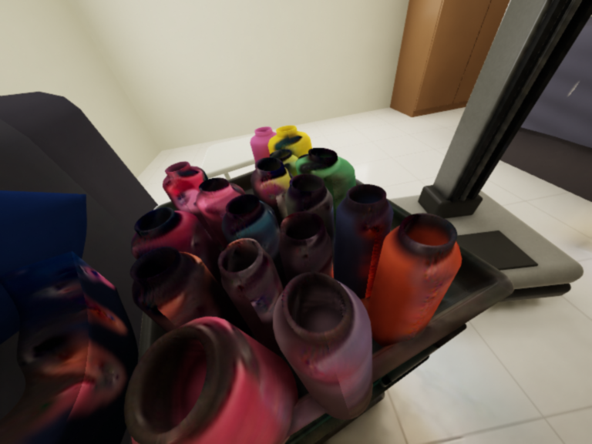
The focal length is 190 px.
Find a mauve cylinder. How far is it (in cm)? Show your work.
Location: (342, 351)
Endpoints: (292, 369), (369, 318)
Size in the image = √((369 − 292)² + (369 − 318)²) = 92 px
Real size ≈ 3.5 cm
Depth = focal length × real size / size in the image = 190 × 3.5 / 92 = 7.2 cm
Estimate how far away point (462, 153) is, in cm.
62.8
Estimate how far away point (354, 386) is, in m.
0.081
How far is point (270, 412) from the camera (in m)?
0.081
